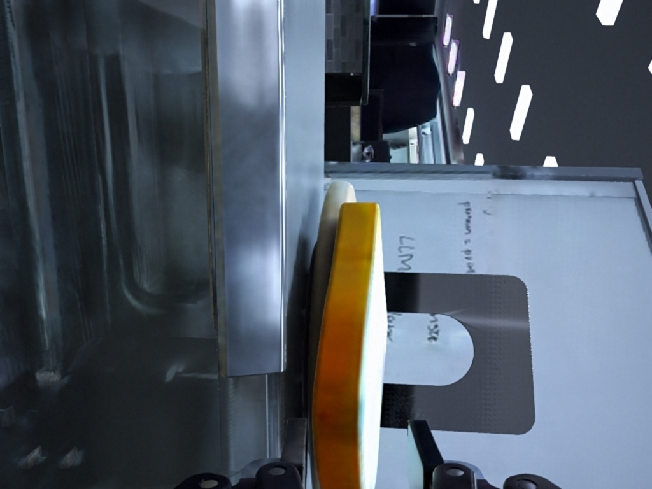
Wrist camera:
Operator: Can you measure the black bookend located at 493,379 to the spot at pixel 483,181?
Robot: 105cm.
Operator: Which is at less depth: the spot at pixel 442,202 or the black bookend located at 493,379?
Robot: The black bookend located at 493,379.
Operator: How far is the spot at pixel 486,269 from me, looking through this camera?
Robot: 122cm.
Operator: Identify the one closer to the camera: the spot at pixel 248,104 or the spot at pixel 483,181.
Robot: The spot at pixel 248,104.
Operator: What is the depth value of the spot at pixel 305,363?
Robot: 29cm.
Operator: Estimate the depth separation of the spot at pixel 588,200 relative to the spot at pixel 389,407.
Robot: 93cm.
